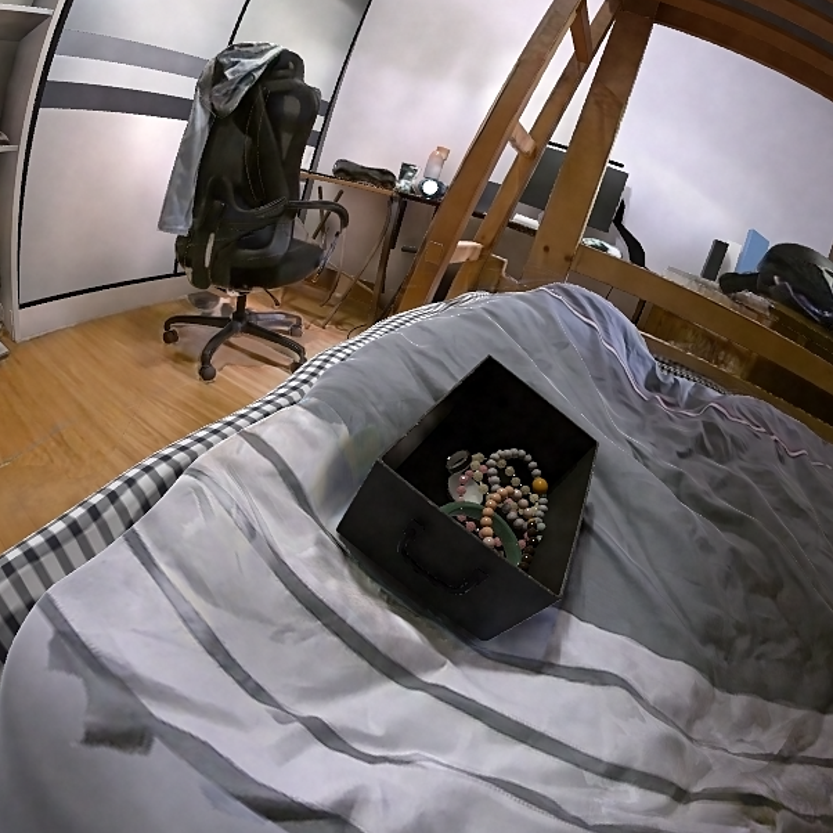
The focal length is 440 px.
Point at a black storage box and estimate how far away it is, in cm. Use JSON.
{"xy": [421, 554], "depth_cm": 23.4}
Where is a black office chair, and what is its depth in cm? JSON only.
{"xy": [220, 249], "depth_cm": 121.4}
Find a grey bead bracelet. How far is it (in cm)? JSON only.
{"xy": [500, 455], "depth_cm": 35.5}
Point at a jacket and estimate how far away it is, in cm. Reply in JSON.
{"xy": [213, 89], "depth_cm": 86.9}
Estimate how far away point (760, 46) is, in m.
0.668
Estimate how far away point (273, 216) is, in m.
1.250
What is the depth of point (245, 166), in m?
1.135
